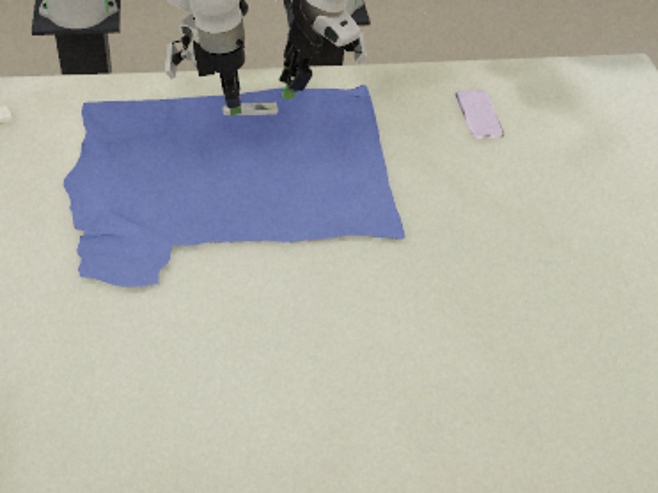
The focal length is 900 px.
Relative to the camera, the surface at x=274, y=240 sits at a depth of 173 cm.
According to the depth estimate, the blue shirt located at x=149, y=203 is 177 cm from the camera.
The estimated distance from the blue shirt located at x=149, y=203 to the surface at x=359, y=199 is 42 cm.
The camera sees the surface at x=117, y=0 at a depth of 219 cm.
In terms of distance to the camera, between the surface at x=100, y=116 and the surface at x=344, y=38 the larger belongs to the surface at x=100, y=116.
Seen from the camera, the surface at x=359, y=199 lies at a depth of 182 cm.
